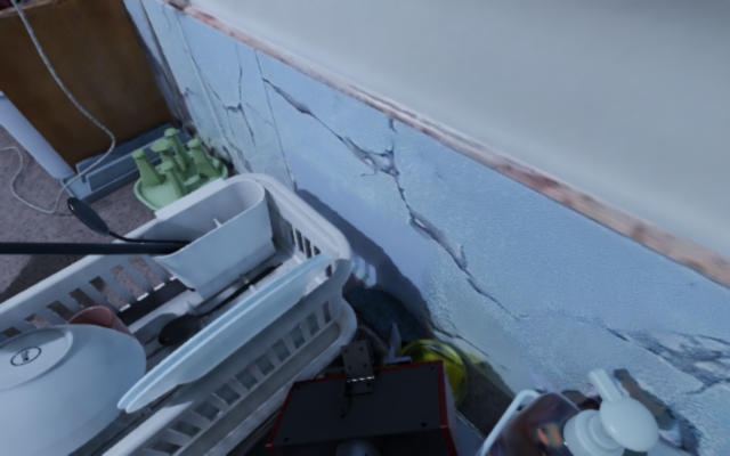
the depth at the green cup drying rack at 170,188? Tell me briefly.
About 69 centimeters.
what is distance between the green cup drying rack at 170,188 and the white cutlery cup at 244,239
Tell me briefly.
Somewhere around 33 centimeters.
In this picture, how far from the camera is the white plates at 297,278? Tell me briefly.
28 centimeters from the camera.
